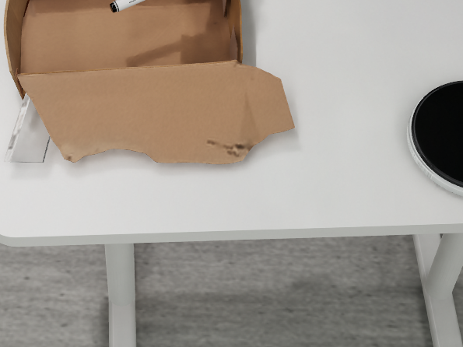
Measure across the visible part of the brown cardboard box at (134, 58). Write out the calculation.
Physical size ≈ 32.5 cm
Opposite edges: (7, 57), (242, 59)
Apparent size = √((242 − 7)² + (59 − 57)²) = 235 px
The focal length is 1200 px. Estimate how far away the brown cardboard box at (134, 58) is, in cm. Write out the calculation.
Depth = focal length × physical size ÷ apparent size = 1200 × 32.5 ÷ 235 = 166.0 cm
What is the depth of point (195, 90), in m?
1.595
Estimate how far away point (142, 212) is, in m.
1.541
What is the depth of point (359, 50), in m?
1.687
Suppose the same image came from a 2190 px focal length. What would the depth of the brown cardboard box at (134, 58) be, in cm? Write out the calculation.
Depth = focal length × physical size ÷ apparent size = 2190 × 32.5 ÷ 235 = 302.9 cm
